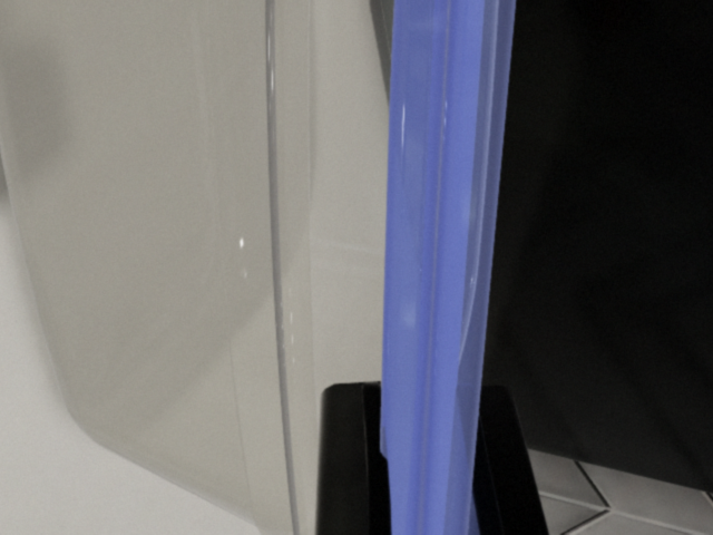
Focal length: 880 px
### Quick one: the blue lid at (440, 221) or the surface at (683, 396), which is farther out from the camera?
surface at (683, 396)

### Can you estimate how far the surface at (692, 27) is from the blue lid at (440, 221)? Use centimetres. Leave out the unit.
23.3

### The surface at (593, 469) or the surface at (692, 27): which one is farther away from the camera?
surface at (593, 469)

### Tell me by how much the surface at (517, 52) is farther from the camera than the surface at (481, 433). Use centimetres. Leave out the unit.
21.4

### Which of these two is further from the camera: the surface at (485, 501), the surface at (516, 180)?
surface at (516, 180)

